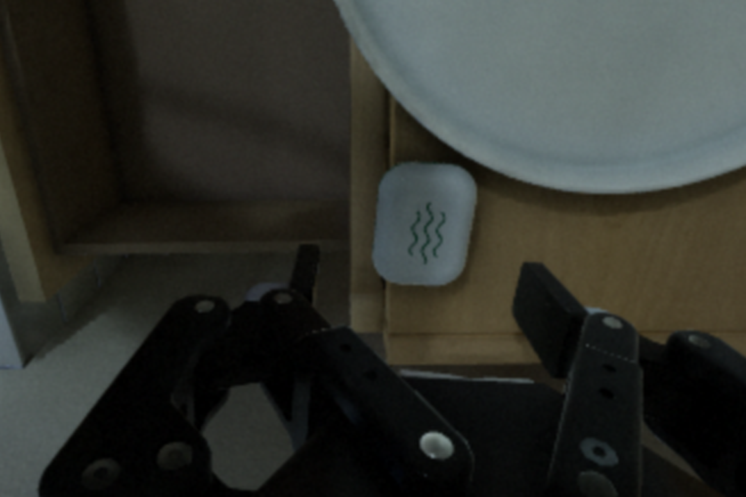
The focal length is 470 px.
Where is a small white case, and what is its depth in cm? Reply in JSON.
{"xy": [425, 224], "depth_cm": 20.6}
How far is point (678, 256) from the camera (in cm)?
23.7
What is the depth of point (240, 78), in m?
0.369
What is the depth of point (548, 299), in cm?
14.0
